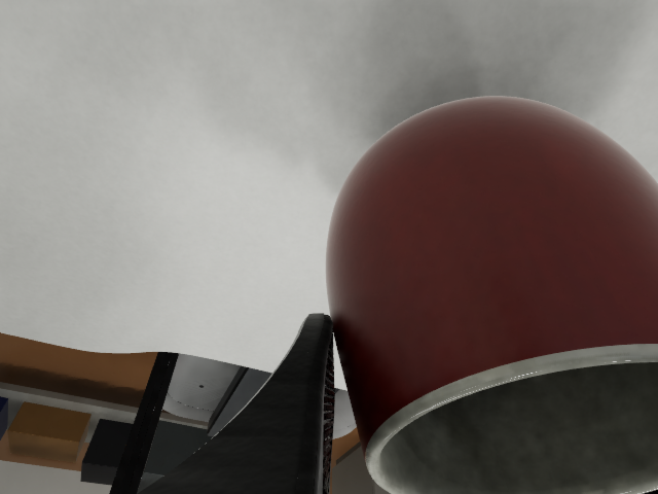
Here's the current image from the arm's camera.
A straight line from the surface at 577,385 to the surface at 207,390 would be 909 mm long.
The nearer to the camera, of the surface at 161,325 and the surface at 543,14, is the surface at 543,14.
Out of the surface at 378,165 and the surface at 577,385, the one further from the camera is the surface at 577,385.
The depth of the surface at 590,474 is 106 mm.
Of the pair the surface at 278,383 and the surface at 207,390, the one farther out is the surface at 207,390.
